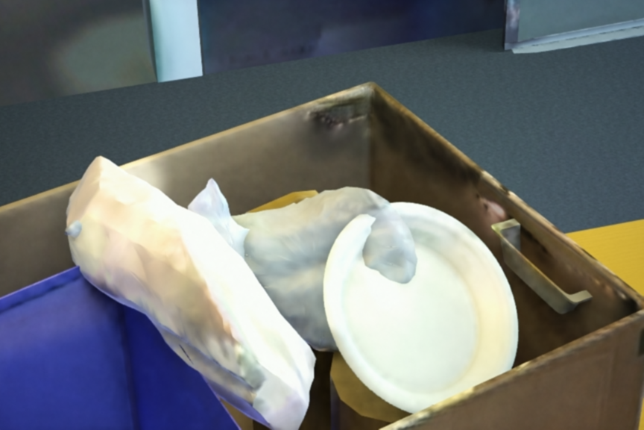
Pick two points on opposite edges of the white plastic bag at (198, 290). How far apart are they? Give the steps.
True span ≈ 7.9 cm
Edges: (161, 334), (234, 250)
Span in the image = √((234 - 161)² + (334 - 250)²) = 111 px
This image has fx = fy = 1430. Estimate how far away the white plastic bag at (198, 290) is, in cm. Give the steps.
Distance = focal length · true span / span in the image = 1430 · 7.9 / 111 = 101.8 cm
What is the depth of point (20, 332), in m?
1.062
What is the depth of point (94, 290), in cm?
107.6
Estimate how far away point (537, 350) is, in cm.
115.8
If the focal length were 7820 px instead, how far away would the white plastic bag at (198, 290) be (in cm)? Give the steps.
Distance = focal length · true span / span in the image = 7820 · 7.9 / 111 = 556.6 cm
